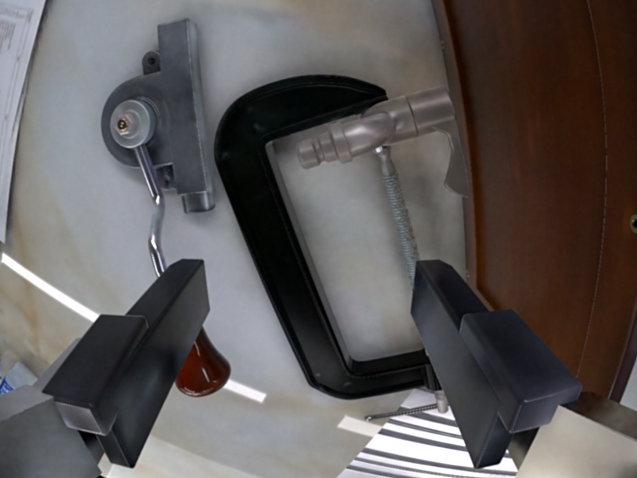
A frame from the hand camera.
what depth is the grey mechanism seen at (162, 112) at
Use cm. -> 24.4
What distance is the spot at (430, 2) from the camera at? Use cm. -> 23.5
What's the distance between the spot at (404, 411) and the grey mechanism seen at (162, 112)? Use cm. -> 35.6
